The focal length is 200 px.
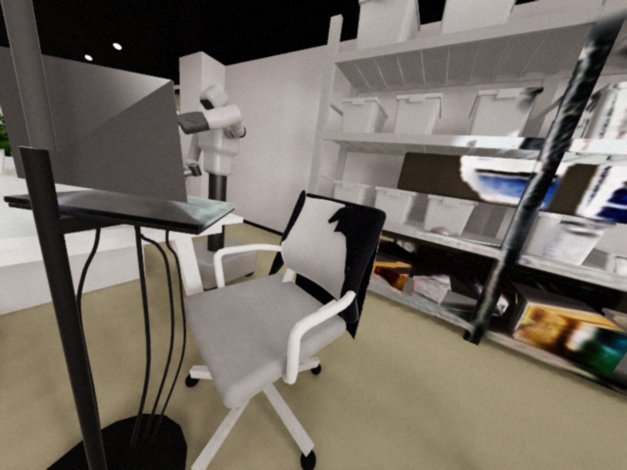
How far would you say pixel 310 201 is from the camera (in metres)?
0.971

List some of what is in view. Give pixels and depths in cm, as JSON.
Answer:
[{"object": "office chair", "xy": [251, 321], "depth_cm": 67.2}, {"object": "jacket", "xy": [369, 228], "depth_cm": 71.4}]

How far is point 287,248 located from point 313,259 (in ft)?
0.510

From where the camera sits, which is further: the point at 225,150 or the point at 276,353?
the point at 225,150

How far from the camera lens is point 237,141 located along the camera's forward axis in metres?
1.495

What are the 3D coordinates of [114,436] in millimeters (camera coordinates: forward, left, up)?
(677, 673, -681)

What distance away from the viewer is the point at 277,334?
2.076ft

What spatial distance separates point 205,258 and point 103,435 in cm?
100.2

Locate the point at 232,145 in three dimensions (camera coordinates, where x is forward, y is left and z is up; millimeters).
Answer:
(1463, 595, 654)

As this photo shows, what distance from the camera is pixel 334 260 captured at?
79.7 cm

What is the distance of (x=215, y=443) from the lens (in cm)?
63.7

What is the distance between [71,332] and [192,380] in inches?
24.78

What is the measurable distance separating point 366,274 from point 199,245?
5.038ft

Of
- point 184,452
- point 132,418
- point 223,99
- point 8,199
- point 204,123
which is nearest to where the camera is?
point 8,199

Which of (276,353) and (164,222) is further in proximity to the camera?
(276,353)

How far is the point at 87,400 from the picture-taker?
0.461 metres

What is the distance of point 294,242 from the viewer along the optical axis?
954 millimetres

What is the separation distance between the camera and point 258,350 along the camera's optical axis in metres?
0.567
